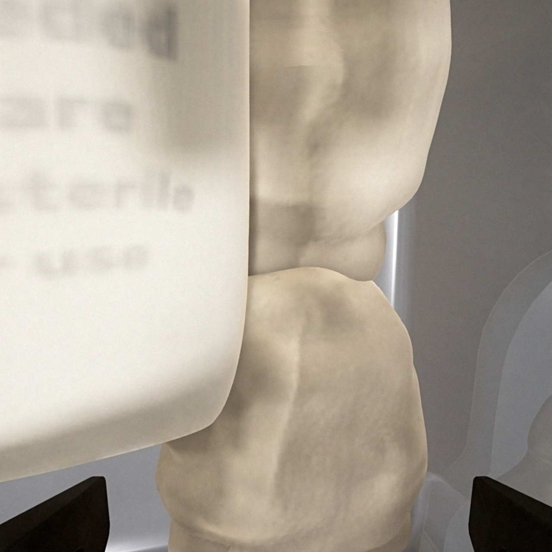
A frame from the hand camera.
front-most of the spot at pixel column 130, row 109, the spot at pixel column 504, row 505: the spot at pixel column 130, row 109
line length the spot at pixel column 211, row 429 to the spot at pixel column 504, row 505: 0.061 m
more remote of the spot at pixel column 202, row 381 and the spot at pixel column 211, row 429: the spot at pixel column 211, row 429
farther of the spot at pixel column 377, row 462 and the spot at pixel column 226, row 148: the spot at pixel column 377, row 462
